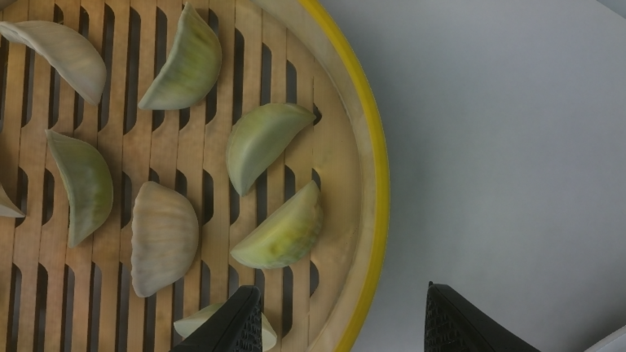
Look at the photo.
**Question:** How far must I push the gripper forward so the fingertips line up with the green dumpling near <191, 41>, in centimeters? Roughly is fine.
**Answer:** about 9 cm

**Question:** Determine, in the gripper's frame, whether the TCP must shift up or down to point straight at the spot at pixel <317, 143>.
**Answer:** up

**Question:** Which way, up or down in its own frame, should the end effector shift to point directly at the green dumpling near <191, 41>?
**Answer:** up

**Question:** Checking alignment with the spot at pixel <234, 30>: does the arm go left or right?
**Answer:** left

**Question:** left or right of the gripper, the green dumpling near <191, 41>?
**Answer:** left

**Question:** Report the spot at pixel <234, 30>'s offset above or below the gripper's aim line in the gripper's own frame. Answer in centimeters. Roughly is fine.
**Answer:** up: 9 cm

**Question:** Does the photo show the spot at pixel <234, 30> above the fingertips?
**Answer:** yes

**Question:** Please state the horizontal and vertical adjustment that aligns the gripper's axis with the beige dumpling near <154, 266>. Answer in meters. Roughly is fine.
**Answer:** left: 0.08 m, then down: 0.02 m

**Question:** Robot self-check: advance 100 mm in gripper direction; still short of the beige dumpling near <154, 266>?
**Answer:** no

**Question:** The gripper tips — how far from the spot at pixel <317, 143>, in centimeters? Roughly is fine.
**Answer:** about 11 cm

